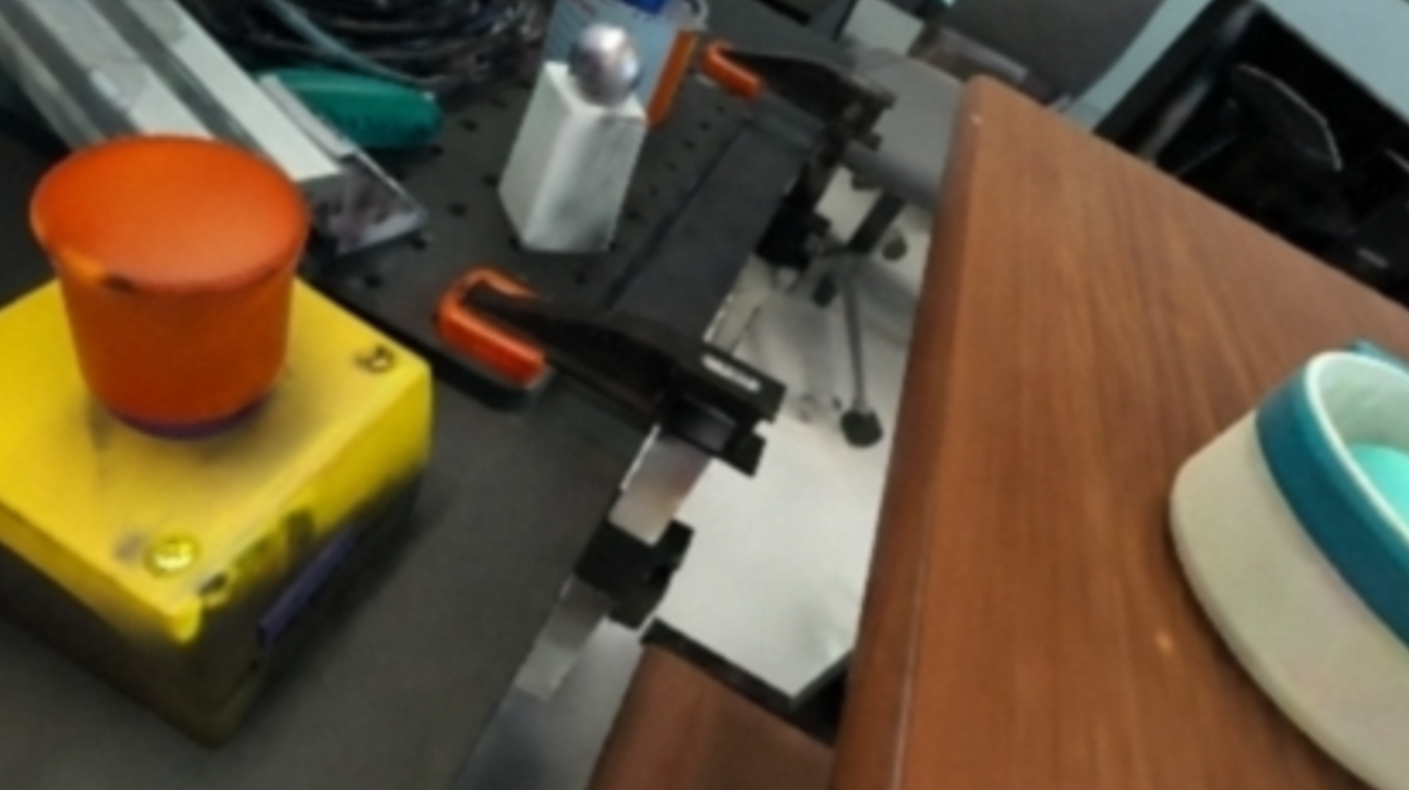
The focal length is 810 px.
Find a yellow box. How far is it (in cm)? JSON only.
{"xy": [193, 391], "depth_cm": 13.7}
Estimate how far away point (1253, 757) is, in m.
0.206
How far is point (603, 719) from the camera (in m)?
0.934
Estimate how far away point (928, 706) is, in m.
0.180
